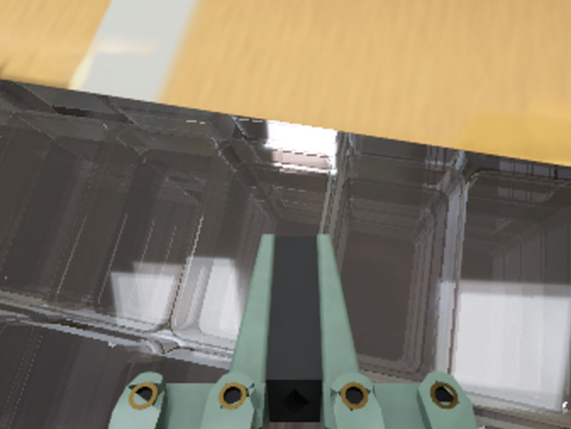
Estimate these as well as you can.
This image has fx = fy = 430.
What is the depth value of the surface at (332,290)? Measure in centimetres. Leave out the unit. 12.5
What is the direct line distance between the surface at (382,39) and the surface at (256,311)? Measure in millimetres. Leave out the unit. 140
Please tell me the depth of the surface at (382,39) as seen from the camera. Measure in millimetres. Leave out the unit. 193
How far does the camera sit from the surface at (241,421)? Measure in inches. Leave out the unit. 3.7
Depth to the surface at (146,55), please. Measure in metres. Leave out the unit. 0.211
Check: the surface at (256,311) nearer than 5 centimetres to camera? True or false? False.
